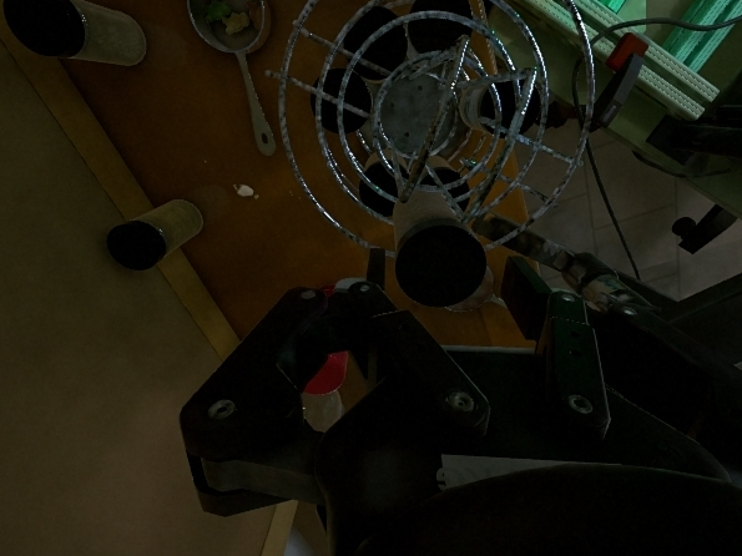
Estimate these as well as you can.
- I need to know whether the metal spice rack at [412, 121] is less than 54 cm from the hand's fingertips.
- Yep
- sideways and vertical correction to aim the gripper at the spice bottle at [120, 38]? [centimeters]
- Left: 25.2 cm and up: 12.2 cm
- Please estimate the fingertips' distance from the spice jar at [168, 220]. [centimeters]
- 30.1 cm
- Is the gripper going to be short of the spot at [120, 84] even after moving 35 cm in the direction it points?
- Nope
- how far is the hand from the spot at [255, 248] at the finger tips
[centimeters]
- 30.8 cm
- Distance between end-effector fingertips and the spot at [50, 296]? [centimeters]
- 30.4 cm
